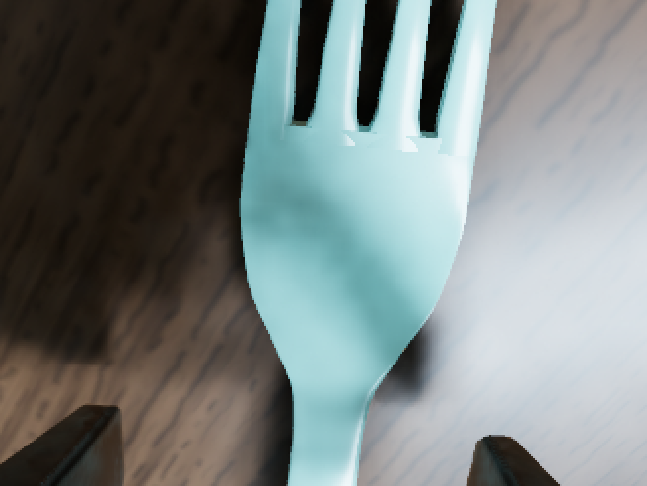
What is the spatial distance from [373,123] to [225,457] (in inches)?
2.28

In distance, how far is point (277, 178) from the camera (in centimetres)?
9.0

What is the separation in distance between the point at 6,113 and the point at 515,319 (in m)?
0.07

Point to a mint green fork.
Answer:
(324, 222)

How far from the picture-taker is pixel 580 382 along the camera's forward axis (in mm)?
106

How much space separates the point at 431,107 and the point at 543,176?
1.6cm

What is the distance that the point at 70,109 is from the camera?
9.0 cm

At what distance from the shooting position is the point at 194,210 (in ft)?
0.32

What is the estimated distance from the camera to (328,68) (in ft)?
0.27

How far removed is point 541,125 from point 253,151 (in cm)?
3.4

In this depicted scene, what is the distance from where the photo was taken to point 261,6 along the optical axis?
84 millimetres

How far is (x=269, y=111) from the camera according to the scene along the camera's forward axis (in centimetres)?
8.5

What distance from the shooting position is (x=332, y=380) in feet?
0.32

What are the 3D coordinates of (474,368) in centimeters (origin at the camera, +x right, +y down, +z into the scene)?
(2.1, 1.7, 10.6)

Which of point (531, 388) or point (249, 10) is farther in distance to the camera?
point (531, 388)

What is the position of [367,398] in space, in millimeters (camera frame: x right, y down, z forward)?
(6, 20, 99)

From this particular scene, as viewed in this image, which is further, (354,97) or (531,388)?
(531,388)
